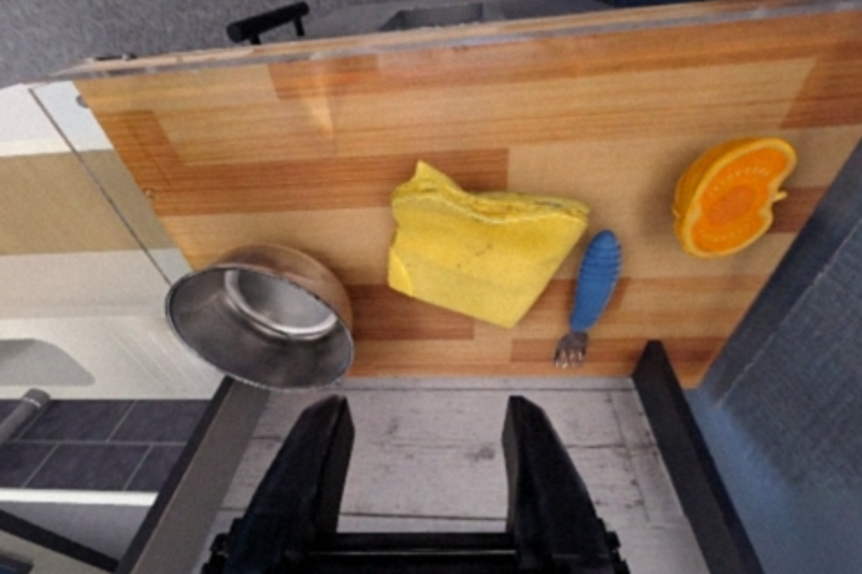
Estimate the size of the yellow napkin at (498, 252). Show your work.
Actual size ≈ 10.6 cm
Edge pixels: (395, 226), (557, 267)
Apparent size = √((557 − 395)² + (267 − 226)²) = 167 px
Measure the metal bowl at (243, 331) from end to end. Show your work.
Actual size ≈ 11.8 cm
Edge pixels: (167, 317), (352, 317)
Apparent size = 352 − 167 = 185 px
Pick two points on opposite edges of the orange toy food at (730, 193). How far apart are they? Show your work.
Actual size ≈ 4.8 cm
Edge pixels: (685, 171), (771, 214)
Apparent size = √((771 − 685)² + (214 − 171)²) = 96 px
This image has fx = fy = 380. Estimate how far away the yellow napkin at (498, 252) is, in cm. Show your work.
Distance = focal length × actual size / apparent size = 380 × 10.6 / 167 = 24.1 cm
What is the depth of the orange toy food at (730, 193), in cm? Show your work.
Distance = focal length × actual size / apparent size = 380 × 4.8 / 96 = 19.0 cm
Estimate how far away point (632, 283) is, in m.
0.262
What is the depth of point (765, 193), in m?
0.184
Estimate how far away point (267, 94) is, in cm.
19.3
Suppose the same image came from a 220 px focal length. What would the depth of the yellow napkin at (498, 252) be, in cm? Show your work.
Distance = focal length × actual size / apparent size = 220 × 10.6 / 167 = 14.0 cm
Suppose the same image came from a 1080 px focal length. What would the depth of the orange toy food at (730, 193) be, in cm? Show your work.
Distance = focal length × actual size / apparent size = 1080 × 4.8 / 96 = 54.0 cm
